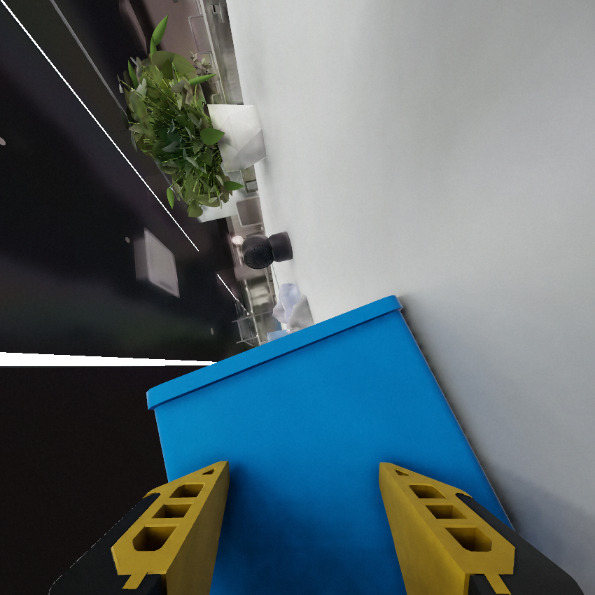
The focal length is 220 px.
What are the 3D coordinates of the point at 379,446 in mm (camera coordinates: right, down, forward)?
(46, 82, 130)

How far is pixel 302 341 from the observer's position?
143 millimetres

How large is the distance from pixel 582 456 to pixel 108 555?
156 mm

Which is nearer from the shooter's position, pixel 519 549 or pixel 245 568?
pixel 519 549

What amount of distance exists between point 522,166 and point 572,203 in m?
0.019

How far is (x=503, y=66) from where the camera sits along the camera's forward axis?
0.228 feet

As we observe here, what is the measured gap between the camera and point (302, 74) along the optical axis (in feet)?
0.726

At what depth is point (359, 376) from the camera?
0.462 feet

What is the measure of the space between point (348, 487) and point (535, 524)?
8.5 centimetres

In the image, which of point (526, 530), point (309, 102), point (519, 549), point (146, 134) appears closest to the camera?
point (519, 549)

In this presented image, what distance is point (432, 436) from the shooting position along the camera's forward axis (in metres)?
0.133

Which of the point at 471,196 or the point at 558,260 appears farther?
the point at 471,196

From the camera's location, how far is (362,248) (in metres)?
0.201

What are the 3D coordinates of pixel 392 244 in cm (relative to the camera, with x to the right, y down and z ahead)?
(6.6, -3.9, 15.6)

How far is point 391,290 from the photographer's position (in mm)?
173

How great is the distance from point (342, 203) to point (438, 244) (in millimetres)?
121

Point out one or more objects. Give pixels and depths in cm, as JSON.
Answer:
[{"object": "green plant", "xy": [165, 89], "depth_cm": 52.6}, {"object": "small black desk fan", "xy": [262, 250], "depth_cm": 58.8}]

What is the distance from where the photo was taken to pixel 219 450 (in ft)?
0.413
